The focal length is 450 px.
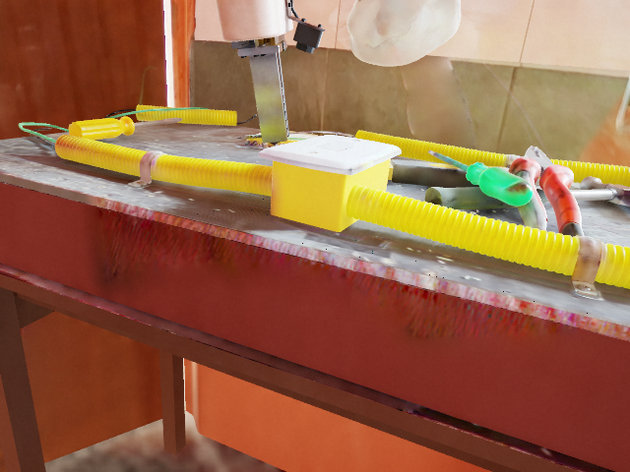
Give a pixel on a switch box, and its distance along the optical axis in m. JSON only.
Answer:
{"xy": [310, 201], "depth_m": 0.330}

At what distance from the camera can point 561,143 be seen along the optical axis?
709mm

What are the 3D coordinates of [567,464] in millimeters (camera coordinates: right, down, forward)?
(147, 133, 263)

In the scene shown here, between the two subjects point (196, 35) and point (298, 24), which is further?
point (196, 35)

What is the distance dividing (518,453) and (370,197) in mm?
186

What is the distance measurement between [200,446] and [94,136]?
0.991 metres

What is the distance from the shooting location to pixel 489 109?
2.409 feet

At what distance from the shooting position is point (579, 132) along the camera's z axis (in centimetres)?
69.5

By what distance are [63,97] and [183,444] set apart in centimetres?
91.8

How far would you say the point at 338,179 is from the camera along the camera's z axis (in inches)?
12.39

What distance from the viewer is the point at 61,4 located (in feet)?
2.748

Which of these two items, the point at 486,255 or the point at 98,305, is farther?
the point at 98,305

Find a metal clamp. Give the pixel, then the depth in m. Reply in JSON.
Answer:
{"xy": [594, 247], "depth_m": 0.273}

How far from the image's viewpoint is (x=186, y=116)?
723mm

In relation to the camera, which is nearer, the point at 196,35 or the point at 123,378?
the point at 196,35

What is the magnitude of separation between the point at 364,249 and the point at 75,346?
1.020 meters

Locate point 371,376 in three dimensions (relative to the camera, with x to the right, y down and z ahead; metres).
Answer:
(0.039, 0.095, 0.307)

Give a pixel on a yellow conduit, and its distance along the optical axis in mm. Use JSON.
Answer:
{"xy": [160, 168], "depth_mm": 391}

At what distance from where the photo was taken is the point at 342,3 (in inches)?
30.54

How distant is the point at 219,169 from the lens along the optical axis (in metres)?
0.372
